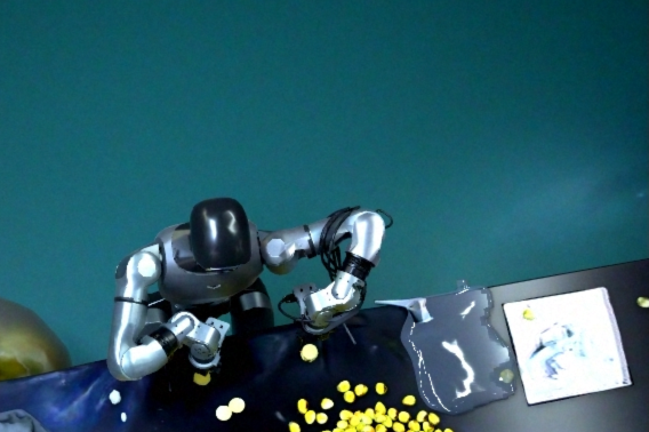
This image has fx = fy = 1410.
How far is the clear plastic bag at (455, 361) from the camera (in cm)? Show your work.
Real span ≈ 27.3 cm
Opposite edges: (431, 295), (473, 409)
Span in the image = √((473 − 431)² + (409 − 295)²) = 121 px
Distance from the camera = focal length × real span / span in the image = 1410 × 27.3 / 121 = 318.1 cm
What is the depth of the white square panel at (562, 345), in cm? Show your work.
Real span ≈ 24.3 cm
Opposite edges: (515, 355), (620, 333)
Span in the image = √((620 − 515)² + (355 − 333)²) = 107 px
Distance from the camera = focal length × real span / span in the image = 1410 × 24.3 / 107 = 320.2 cm
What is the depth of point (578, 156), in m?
4.170
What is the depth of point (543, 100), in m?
4.250
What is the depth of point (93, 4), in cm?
430.4
